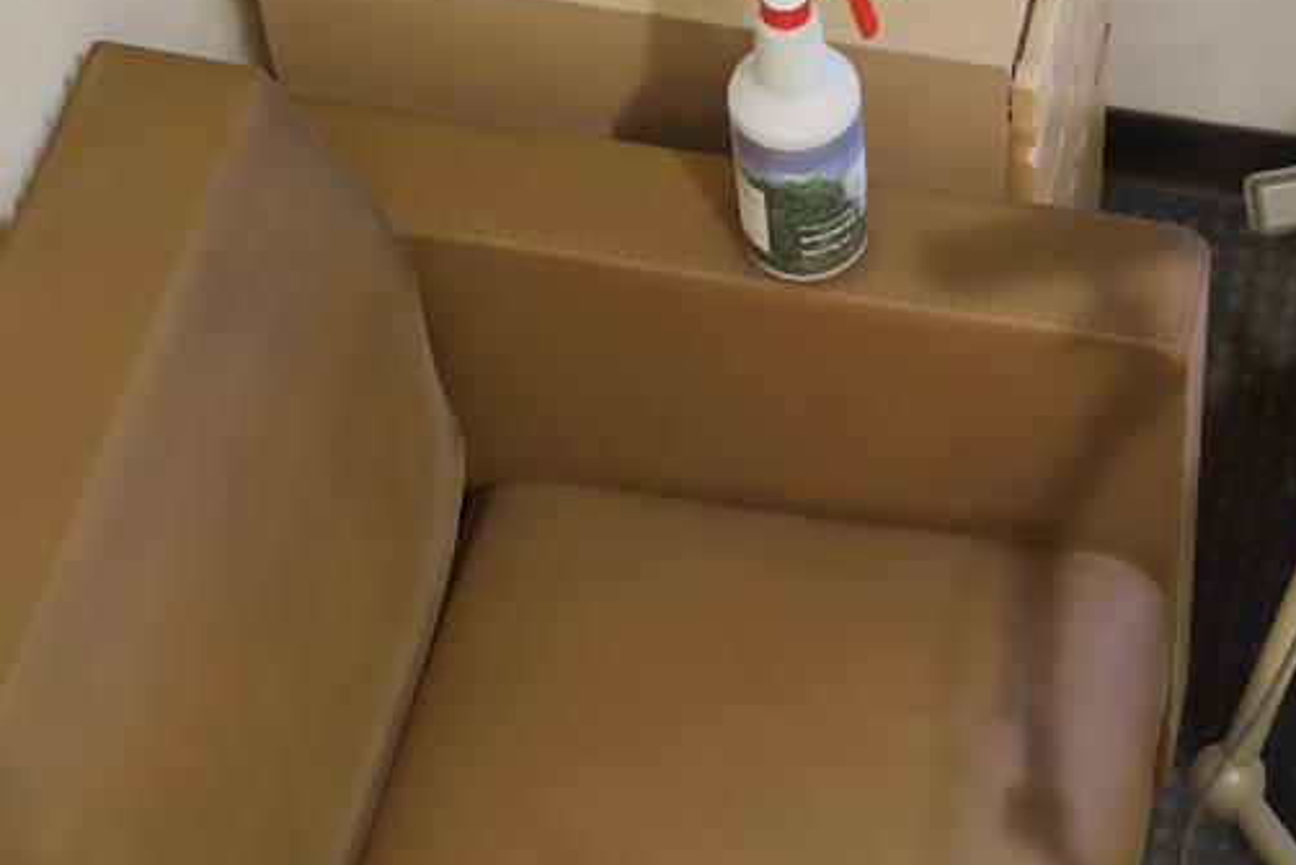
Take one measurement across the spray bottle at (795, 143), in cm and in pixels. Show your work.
Physical span ≈ 8.4 cm
Opposite edges: (733, 150), (862, 136)
Span in pixels = √((862 - 733)² + (150 - 136)²) = 130 px
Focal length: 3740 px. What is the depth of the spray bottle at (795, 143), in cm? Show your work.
Depth = focal length × physical span / span in pixels = 3740 × 8.4 / 130 = 241.7 cm
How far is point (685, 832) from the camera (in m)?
2.546
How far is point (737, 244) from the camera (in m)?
2.541
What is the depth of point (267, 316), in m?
2.386
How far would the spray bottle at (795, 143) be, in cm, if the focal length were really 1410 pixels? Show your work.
Depth = focal length × physical span / span in pixels = 1410 × 8.4 / 130 = 91.1 cm
